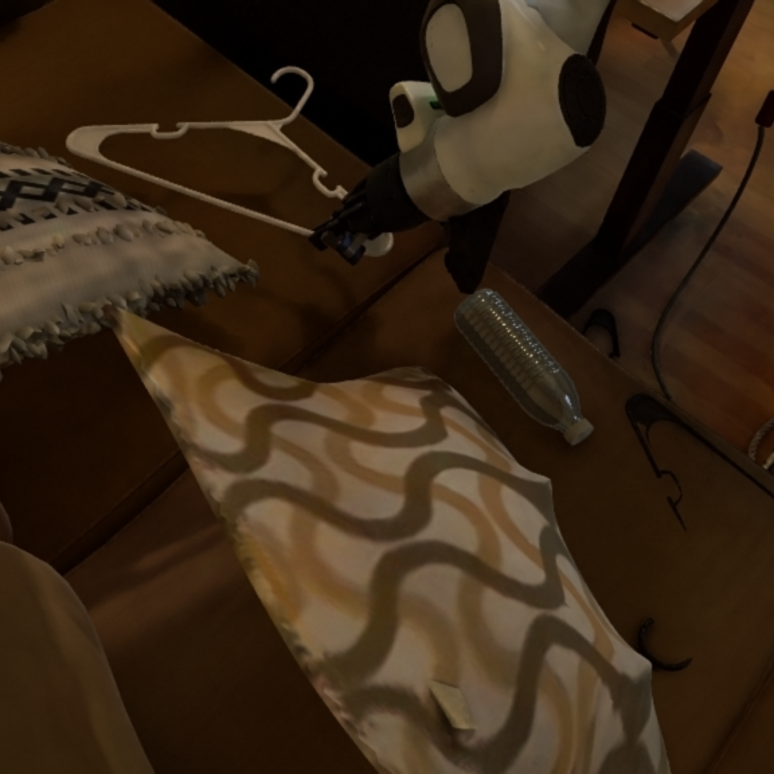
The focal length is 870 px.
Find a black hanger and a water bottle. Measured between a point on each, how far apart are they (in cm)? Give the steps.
Black hanger: at (647, 403), depth ≈ 96.8 cm
Water bottle: at (519, 368), depth ≈ 92.4 cm
Difference across the image ≈ 15.6 cm
Depth difference = 96.8 - 92.4 = 4.4 cm
Straight-line distance = √(difference across the image² + depth difference²) = √(15.6² + 4.4²) = 16.2 cm
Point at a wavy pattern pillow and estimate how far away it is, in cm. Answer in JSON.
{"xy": [367, 507], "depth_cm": 62.9}
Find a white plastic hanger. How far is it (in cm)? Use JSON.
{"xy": [85, 147], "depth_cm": 99.7}
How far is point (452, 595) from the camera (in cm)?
59.9
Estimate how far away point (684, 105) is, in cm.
124.0
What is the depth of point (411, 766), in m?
0.504
